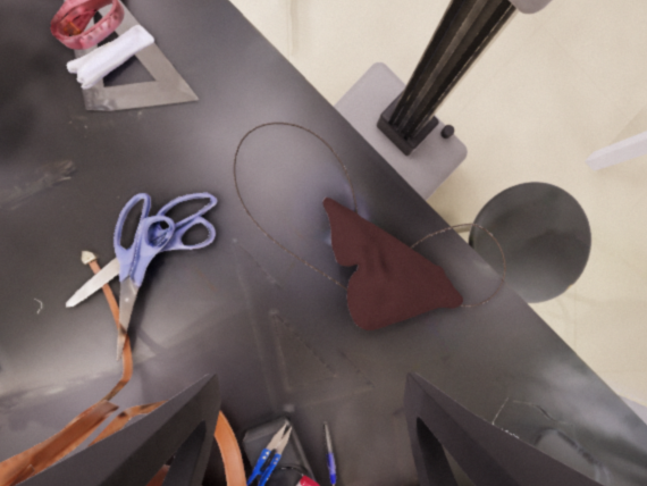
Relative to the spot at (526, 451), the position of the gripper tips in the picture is higher.
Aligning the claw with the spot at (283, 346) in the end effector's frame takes 2 inches left and 6 inches down.
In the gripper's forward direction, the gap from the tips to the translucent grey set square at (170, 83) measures 13 inches.
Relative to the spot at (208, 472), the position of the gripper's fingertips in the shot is higher.
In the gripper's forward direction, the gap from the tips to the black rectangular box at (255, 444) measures 7 inches.
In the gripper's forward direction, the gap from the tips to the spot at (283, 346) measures 9 inches.
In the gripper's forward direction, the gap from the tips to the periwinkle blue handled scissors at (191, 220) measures 11 inches.
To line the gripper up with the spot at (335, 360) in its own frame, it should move 1 inch right and 6 inches down.
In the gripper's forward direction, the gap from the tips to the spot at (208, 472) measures 7 inches.
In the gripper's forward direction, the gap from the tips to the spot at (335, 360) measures 9 inches.
